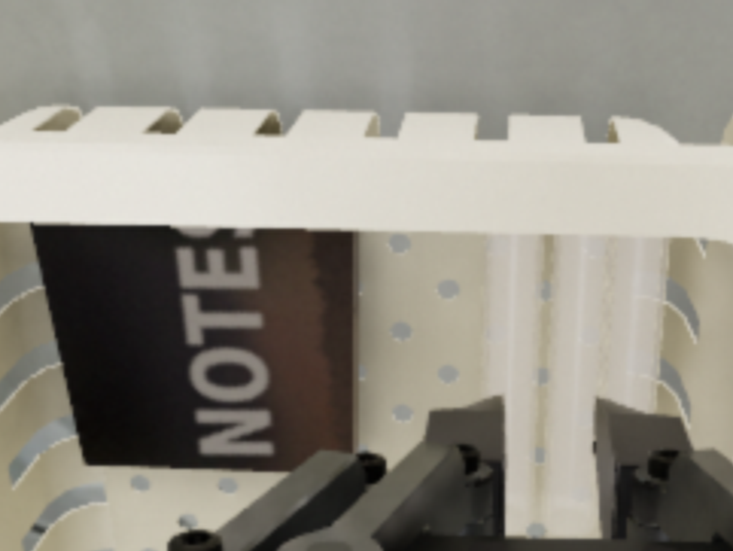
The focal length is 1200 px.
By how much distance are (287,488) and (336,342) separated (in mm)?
126

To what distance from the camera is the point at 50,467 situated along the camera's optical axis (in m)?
0.30

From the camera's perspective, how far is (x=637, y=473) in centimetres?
16.4

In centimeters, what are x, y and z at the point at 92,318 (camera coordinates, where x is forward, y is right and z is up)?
(27.1, -5.9, -0.9)

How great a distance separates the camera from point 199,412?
0.28 m

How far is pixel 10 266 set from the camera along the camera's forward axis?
27.4 cm

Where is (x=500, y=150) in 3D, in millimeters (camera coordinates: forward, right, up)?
(176, 20, 18)

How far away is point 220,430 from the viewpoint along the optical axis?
28.1 centimetres

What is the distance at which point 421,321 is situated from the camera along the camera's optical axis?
278 mm

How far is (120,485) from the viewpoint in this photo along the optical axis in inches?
12.14

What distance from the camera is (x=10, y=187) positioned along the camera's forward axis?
0.19 metres

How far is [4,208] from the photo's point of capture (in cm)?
18.8

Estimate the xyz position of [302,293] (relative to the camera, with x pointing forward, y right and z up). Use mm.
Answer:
(263, -13, -4)

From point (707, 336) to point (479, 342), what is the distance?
0.195ft
